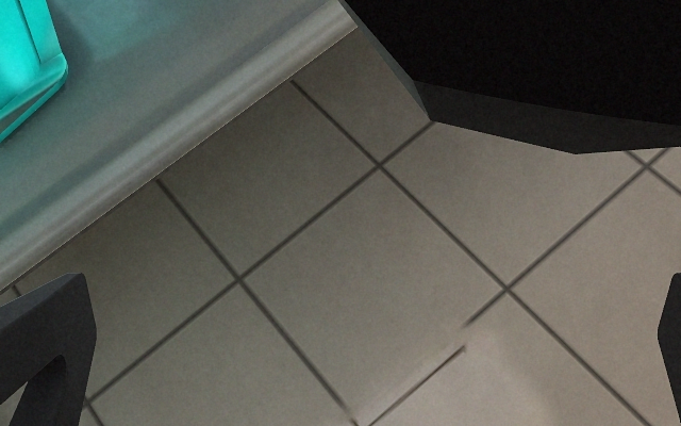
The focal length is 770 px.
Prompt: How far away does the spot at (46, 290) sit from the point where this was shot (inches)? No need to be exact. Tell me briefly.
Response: Maybe 5 inches.

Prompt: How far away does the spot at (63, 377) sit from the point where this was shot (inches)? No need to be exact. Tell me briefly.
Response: Maybe 5 inches.

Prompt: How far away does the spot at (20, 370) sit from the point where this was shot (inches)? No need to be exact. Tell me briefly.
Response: Maybe 4 inches.

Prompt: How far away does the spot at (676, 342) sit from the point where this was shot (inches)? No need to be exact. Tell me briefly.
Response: Maybe 5 inches.

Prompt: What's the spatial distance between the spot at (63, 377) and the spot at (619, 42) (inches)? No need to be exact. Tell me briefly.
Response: 5 inches or so.

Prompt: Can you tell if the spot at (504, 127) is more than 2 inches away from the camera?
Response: No

